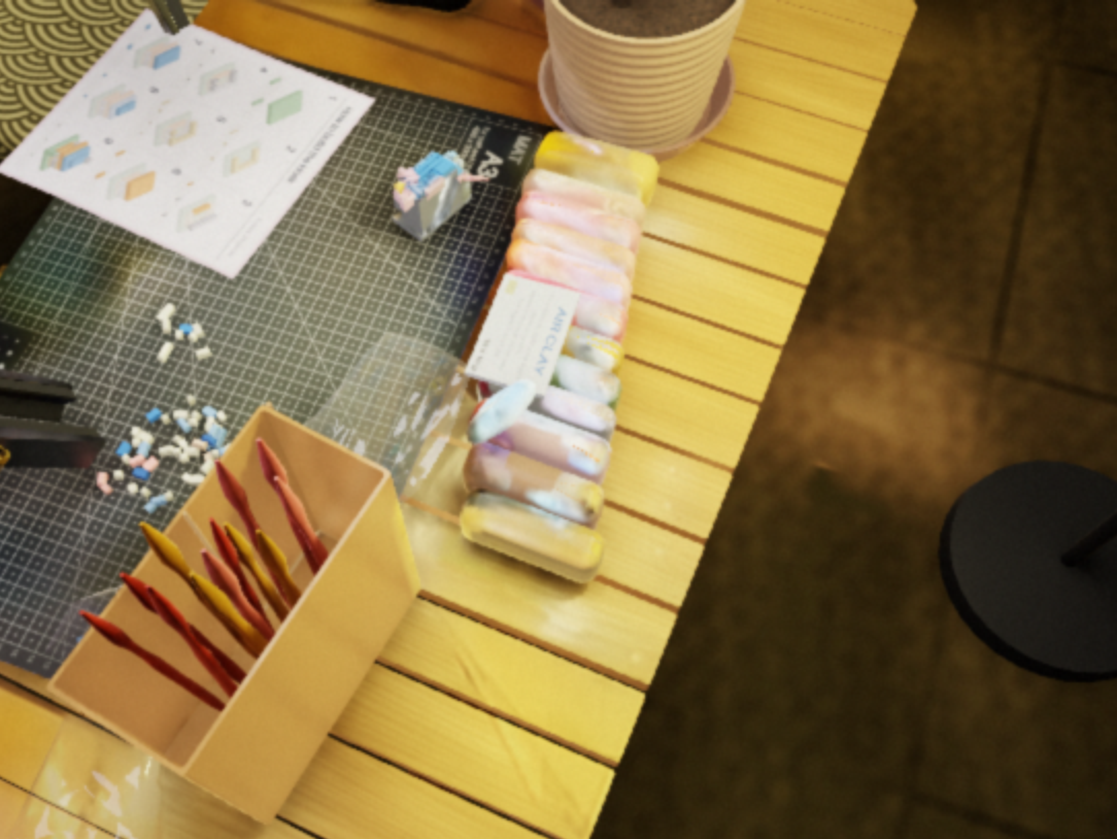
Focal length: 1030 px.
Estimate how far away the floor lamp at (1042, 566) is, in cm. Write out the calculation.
Physical size ≈ 18.5 cm
Opposite edges: (1042, 460), (1042, 675)
Apparent size = 675 − 460 = 215 px
Distance from the camera = focal length × physical size / apparent size = 1030 × 18.5 / 215 = 88.6 cm
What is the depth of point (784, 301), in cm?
64.0
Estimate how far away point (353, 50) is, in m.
0.742
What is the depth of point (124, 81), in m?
0.727
